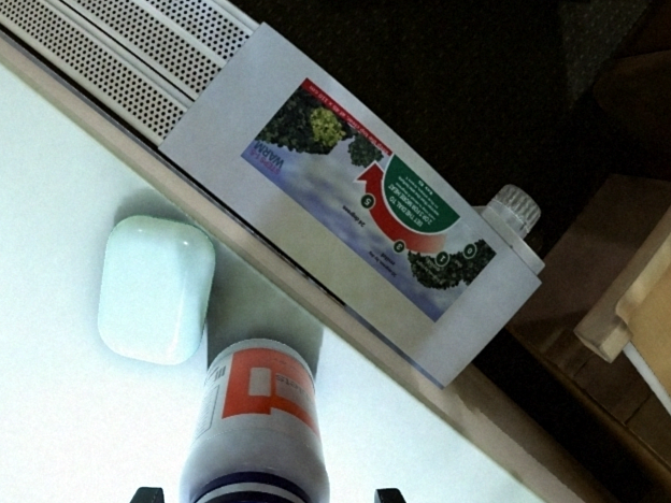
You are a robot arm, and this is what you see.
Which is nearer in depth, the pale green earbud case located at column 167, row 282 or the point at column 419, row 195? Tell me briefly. The pale green earbud case located at column 167, row 282.
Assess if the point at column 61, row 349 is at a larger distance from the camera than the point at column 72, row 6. no
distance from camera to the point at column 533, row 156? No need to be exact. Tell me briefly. 102 centimeters, roughly.
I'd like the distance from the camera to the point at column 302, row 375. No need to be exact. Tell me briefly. Around 20 centimeters.
